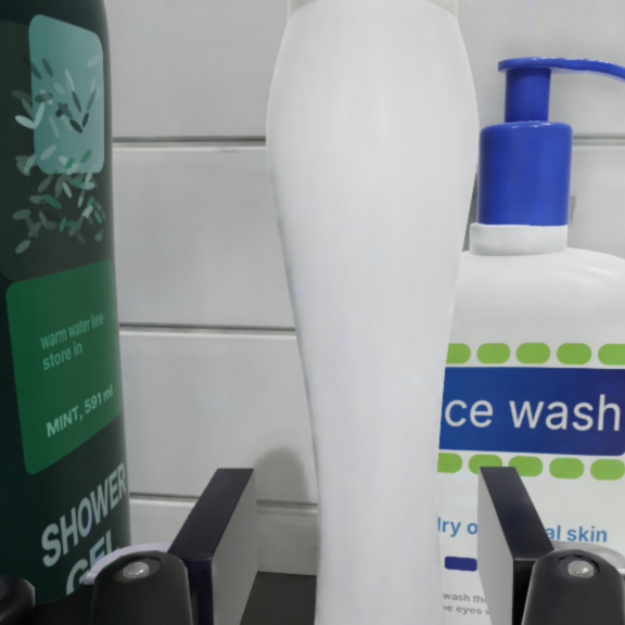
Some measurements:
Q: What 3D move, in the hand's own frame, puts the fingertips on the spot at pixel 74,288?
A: 7.3 centimetres to the left, 3.9 centimetres up, 4.4 centimetres forward
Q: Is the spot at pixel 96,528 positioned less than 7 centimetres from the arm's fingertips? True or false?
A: false
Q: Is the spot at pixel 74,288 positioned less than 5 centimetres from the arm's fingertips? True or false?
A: false
